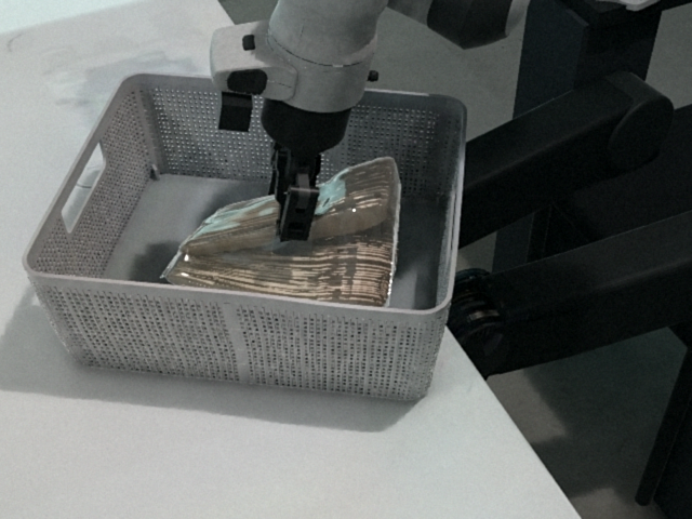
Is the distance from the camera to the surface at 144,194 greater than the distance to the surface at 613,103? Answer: no
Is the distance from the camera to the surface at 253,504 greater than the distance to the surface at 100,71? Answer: no
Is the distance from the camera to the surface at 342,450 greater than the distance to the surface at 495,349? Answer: no
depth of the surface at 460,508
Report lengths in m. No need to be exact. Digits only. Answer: 0.82
